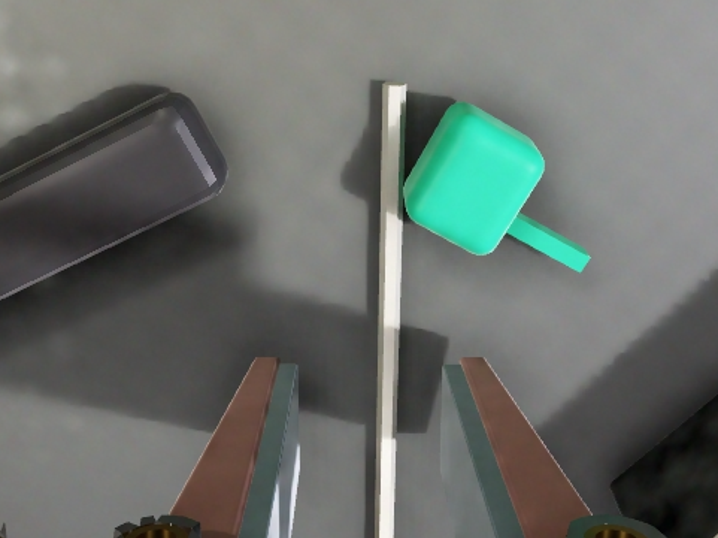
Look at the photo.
Q1. Find the depth of the long thin rod at pixel (388, 372). Measure in inches.
A1. Approximately 6.1 inches

Q2. Please give distance of the point at (690, 29) from the long thin rod at pixel (388, 372). Measure in inches.
A2. Approximately 2.9 inches

Q3. Find the distance between the point at (264, 117) and the camera. Measure in inches.
A3. Approximately 5.5 inches

Q4. Estimate how far from the lens the point at (117, 30) is. Measure in inches.
A4. Approximately 5.3 inches

Q5. For the log: distance between the point at (496, 268) and the point at (221, 467) (inches)?
A5. Approximately 2.5 inches

